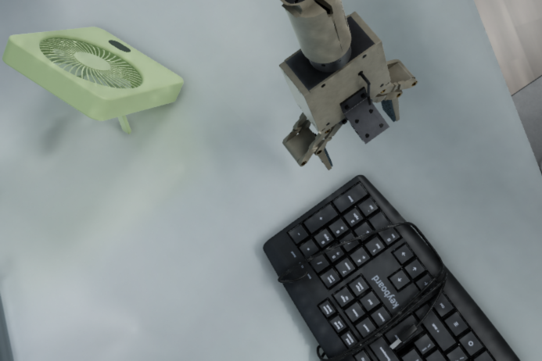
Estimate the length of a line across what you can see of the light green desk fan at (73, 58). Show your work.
Real size ~ 14.9 cm
Edge pixels: (30, 32), (152, 107)
Size in the image = sqrt((152 - 30)**2 + (107 - 32)**2) = 143 px
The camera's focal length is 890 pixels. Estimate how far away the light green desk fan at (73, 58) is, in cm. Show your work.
Depth = focal length * real size / size in the image = 890 * 14.9 / 143 = 92.7 cm
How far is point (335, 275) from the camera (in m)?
0.928
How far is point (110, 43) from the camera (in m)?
1.019
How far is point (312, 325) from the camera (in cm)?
92.0
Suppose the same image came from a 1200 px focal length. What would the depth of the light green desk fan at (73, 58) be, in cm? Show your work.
Depth = focal length * real size / size in the image = 1200 * 14.9 / 143 = 125.0 cm
